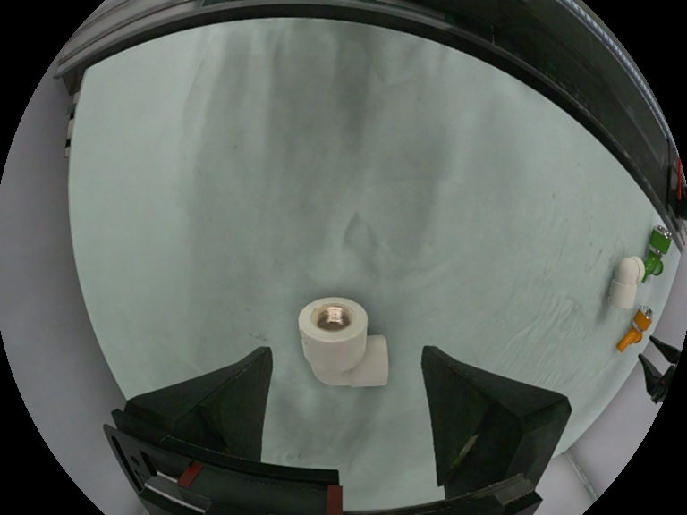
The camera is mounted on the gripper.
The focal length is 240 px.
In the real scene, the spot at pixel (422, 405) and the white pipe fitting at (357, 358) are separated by 12 cm, point to point.
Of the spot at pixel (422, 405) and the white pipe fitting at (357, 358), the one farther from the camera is the spot at pixel (422, 405).
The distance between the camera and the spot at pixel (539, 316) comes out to 16 cm.
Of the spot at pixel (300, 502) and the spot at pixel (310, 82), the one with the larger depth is the spot at pixel (310, 82).
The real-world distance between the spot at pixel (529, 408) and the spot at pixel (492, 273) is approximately 12 cm.
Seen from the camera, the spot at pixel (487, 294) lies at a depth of 15 cm.
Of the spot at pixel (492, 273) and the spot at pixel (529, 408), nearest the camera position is the spot at pixel (529, 408).
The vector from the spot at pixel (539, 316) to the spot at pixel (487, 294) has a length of 7 cm.
